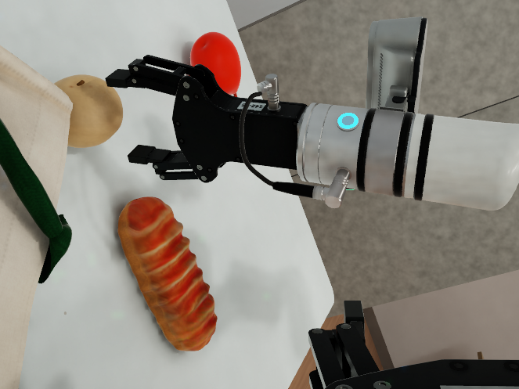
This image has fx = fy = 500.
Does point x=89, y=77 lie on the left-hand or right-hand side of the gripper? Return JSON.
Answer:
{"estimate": "left"}
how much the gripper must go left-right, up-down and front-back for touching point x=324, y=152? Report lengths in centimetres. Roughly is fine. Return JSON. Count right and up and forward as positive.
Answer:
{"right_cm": -5, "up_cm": 5, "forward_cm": 13}
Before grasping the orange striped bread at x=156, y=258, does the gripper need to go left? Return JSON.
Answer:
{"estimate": true}
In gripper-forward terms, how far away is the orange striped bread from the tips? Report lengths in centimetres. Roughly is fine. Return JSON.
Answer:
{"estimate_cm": 21}
